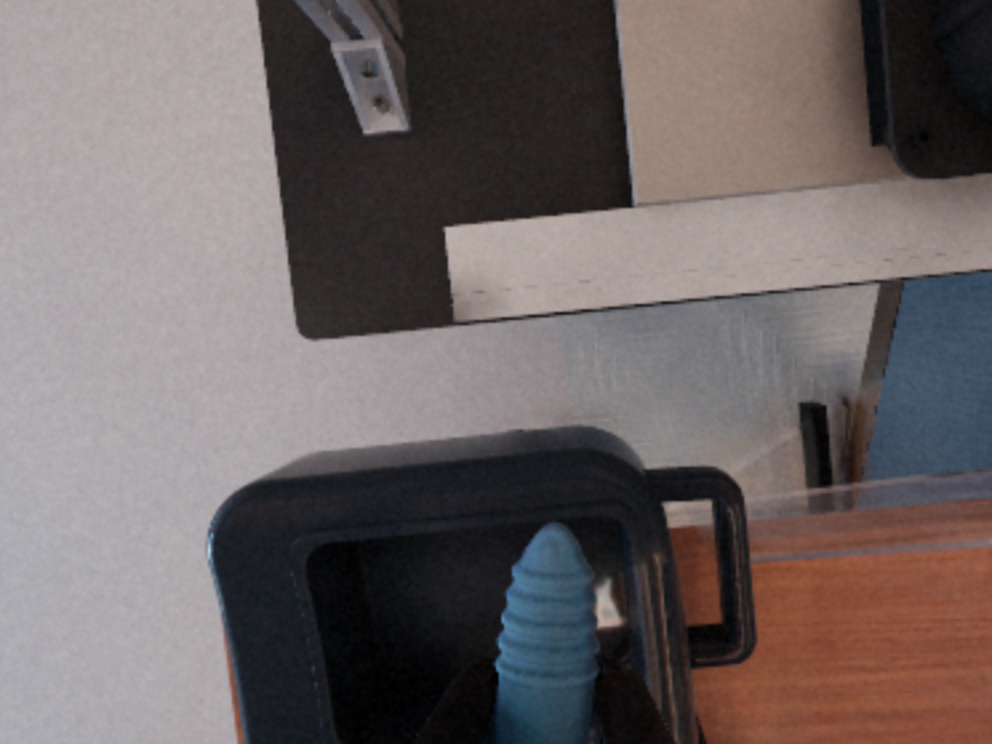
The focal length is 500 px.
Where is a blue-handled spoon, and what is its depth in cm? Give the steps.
Location: (534, 649)
Endpoints: (498, 680), (594, 680)
Size in pixels = 594 - 498 = 96 px
True size ≈ 2.2 cm
Distance = focal length × true size / size in pixels = 500 × 2.2 / 96 = 11.5 cm
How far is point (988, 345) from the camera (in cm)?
54.0
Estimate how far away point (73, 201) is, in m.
0.89
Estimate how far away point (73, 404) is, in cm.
90.1
